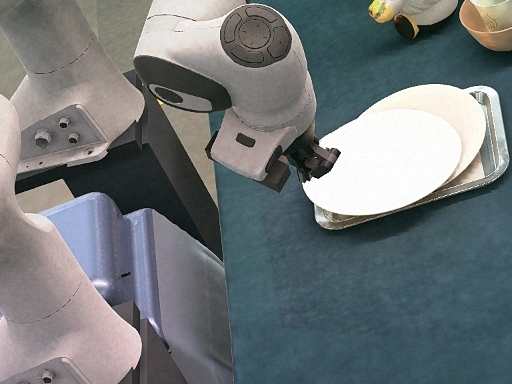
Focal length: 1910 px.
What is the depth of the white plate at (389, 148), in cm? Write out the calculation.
True size ~ 20.9 cm
Edges: (303, 188), (459, 136)
Apparent size = sqrt((459 - 303)**2 + (188 - 136)**2) = 164 px
Distance from the camera = focal length * true size / apparent size = 1910 * 20.9 / 164 = 243.4 cm
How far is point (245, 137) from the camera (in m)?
2.02
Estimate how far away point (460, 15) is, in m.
2.56
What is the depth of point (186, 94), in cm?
195.6
